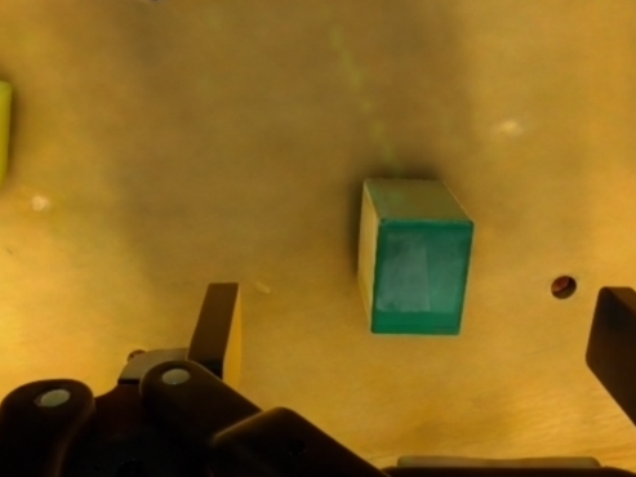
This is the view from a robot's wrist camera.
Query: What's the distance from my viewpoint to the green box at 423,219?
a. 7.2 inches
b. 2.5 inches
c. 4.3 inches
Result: a
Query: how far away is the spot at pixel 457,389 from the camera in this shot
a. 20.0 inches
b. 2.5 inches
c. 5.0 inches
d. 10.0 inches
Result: d
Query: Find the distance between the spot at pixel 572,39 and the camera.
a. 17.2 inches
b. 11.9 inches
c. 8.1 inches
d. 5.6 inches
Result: c
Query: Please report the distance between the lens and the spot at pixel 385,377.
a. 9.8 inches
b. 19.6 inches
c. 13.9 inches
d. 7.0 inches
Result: a
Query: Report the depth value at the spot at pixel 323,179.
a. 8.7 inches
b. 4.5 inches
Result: a
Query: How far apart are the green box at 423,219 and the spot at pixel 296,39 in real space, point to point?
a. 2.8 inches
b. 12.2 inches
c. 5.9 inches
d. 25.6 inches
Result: a
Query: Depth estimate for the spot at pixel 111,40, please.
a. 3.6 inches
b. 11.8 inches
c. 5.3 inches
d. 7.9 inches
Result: d
